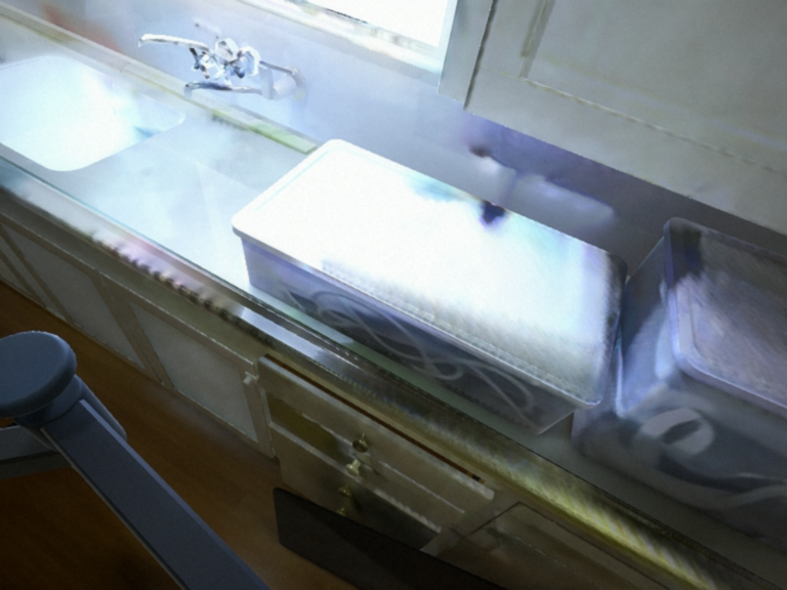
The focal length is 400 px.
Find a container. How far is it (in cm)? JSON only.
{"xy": [461, 258], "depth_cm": 62.4}
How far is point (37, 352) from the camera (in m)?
0.180
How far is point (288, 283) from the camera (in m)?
0.640
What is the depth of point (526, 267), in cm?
62.9
